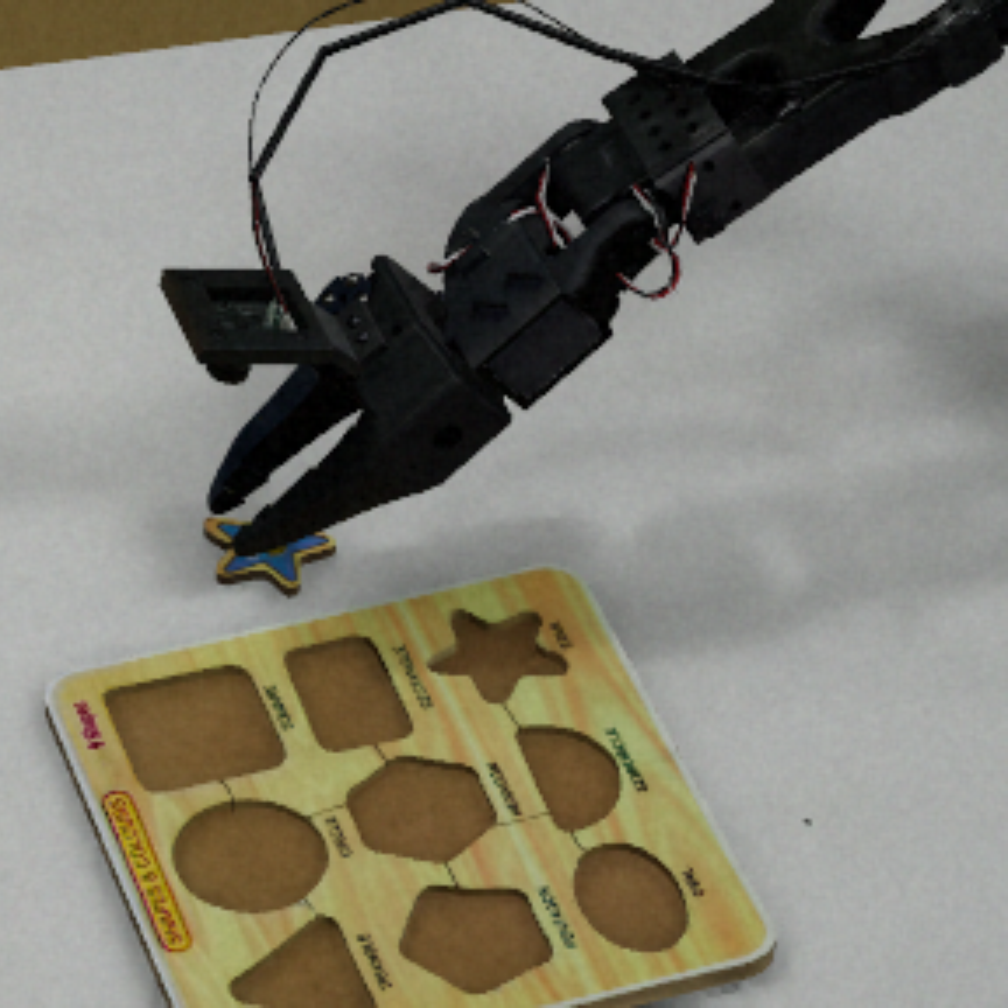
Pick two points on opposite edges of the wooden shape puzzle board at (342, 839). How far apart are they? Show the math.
Actual size ≈ 18.6 cm
Edges: (119, 889), (683, 763)
Apparent size = √((683 − 119)² + (889 − 763)²) = 578 px
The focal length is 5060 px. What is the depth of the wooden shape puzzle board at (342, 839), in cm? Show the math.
Distance from the camera = focal length × actual size ÷ apparent size = 5060 × 18.6 ÷ 578 = 162.8 cm
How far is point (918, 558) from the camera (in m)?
1.687
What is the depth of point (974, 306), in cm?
178.9
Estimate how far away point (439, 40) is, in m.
1.903
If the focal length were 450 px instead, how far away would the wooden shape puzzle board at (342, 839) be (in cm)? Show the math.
Distance from the camera = focal length × actual size ÷ apparent size = 450 × 18.6 ÷ 578 = 14.5 cm
